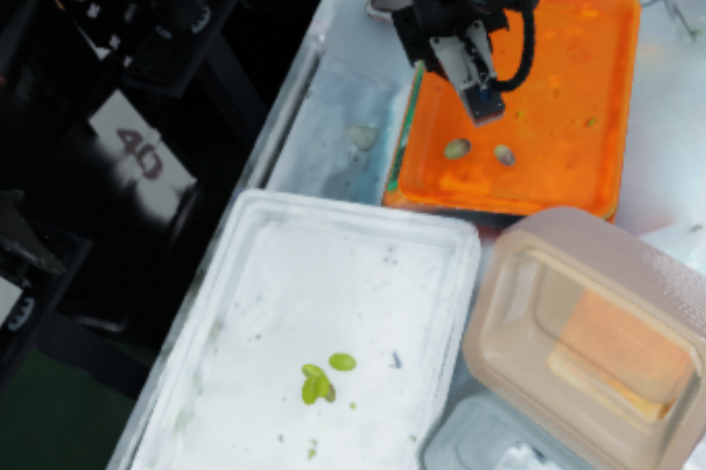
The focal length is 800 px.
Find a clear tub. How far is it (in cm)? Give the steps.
Position in the image: (603, 315)
Opposite edges: (478, 291), (697, 437)
Span in pixels = sqrt((697 - 478)**2 + (437 - 291)**2) = 263 px
Physical span ~ 20.3 cm
Depth = focal length * physical span / span in pixels = 800 * 20.3 / 263 = 61.7 cm
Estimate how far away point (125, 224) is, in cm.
154.8
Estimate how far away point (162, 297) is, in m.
1.715
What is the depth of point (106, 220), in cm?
148.1
